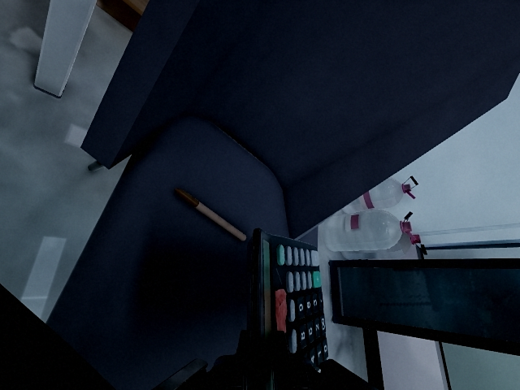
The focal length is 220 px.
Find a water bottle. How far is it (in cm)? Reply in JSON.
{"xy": [370, 223], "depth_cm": 136.1}
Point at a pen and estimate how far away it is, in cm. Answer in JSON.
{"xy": [206, 210], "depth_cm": 28.7}
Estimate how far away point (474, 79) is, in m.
0.260
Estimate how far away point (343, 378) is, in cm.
10.4
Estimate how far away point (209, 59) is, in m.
0.223
